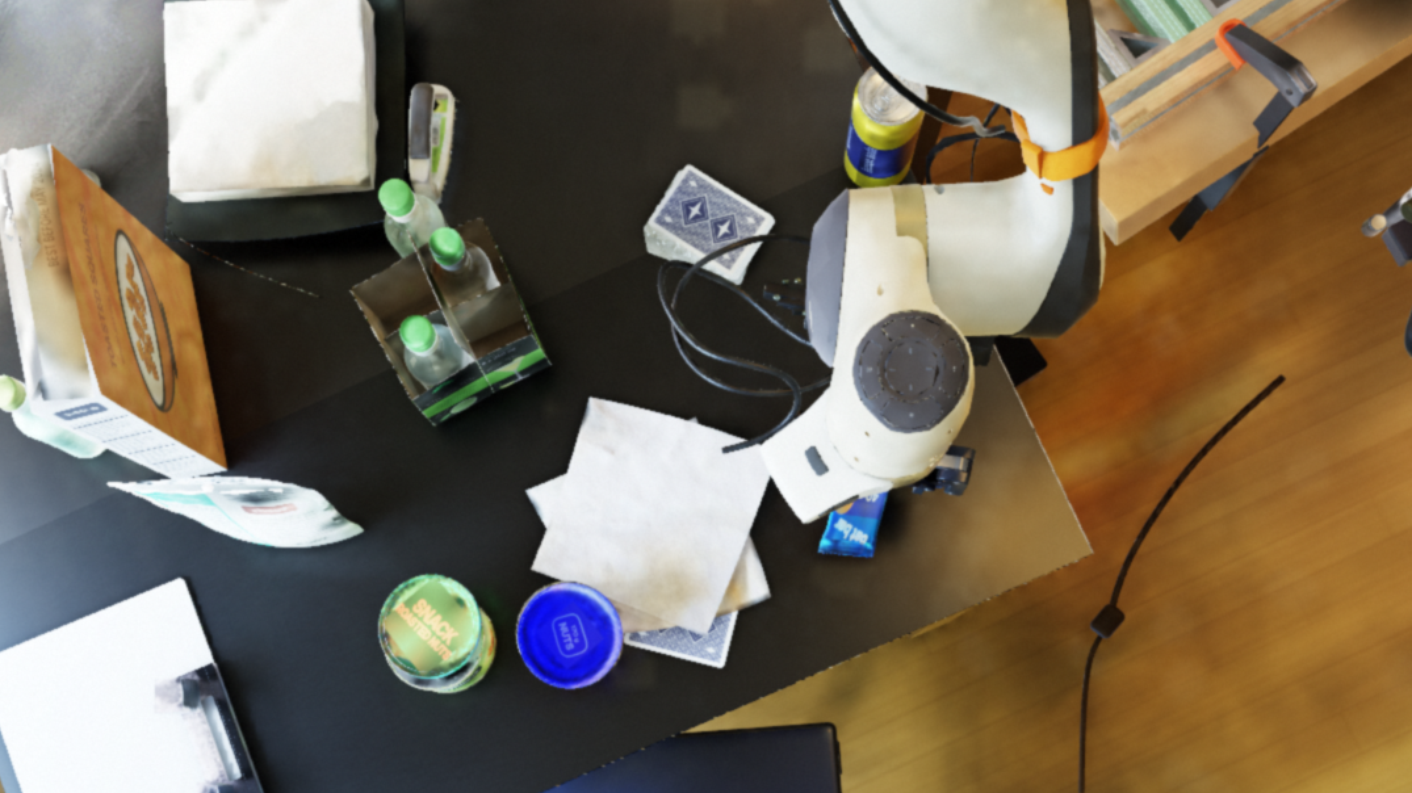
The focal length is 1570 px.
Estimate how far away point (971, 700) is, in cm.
202.9
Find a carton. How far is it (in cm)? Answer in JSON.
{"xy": [122, 297], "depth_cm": 121.0}
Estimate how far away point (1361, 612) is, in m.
1.99
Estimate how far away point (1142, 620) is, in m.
2.02
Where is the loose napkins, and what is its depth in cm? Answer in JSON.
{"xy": [683, 532], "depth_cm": 132.9}
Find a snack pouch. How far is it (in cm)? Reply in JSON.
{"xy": [235, 500], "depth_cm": 122.0}
